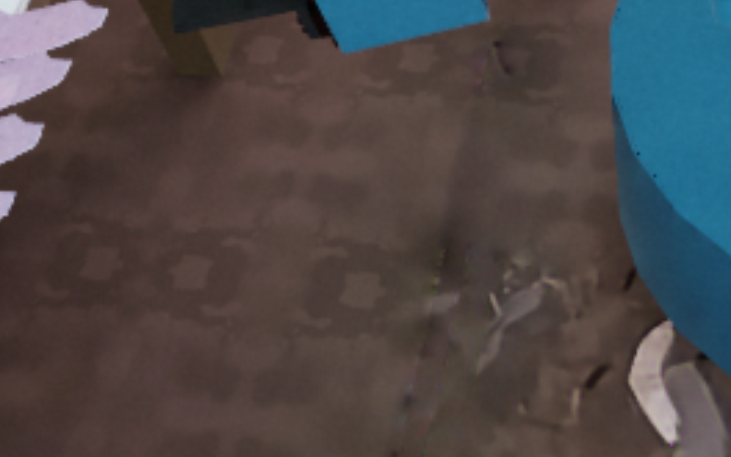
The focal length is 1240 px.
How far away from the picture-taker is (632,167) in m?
1.094

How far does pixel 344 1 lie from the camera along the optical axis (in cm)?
64.5

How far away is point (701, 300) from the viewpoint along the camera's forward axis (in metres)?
1.113

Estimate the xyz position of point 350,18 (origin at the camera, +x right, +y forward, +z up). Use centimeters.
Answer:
(-0.8, 65.6, 11.2)

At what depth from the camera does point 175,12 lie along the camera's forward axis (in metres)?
0.677

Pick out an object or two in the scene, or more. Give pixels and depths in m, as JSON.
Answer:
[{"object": "curved white scrap", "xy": [643, 369], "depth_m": 1.250}]

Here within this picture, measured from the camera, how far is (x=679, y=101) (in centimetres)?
108.3

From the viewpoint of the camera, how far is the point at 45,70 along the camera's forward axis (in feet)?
2.208

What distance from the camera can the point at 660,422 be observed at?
4.007ft

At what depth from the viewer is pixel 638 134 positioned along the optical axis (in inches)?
42.29
